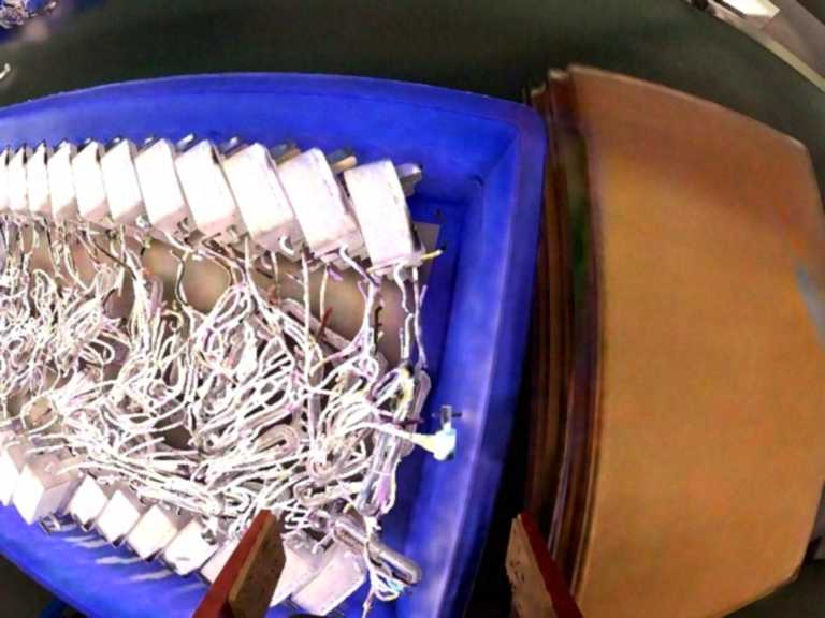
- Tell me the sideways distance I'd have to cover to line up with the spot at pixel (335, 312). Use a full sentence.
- With respect to the gripper tips, the lateral displacement of the spot at pixel (335, 312) is 4.4 centimetres left.
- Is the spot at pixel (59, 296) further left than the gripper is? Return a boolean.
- true
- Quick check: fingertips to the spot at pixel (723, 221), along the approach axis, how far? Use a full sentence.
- For the fingertips to be even with the spot at pixel (723, 221), the arm must advance 12.2 centimetres.
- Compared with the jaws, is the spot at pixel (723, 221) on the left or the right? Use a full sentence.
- The lateral correction needed for the spot at pixel (723, 221) is to the right.
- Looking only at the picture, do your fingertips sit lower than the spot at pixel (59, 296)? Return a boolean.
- True.
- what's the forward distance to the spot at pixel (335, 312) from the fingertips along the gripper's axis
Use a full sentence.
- The forward distance from the fingertips along the gripper's pointing direction to the spot at pixel (335, 312) is 15.0 centimetres.
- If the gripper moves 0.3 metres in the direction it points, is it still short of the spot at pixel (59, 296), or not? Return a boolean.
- false
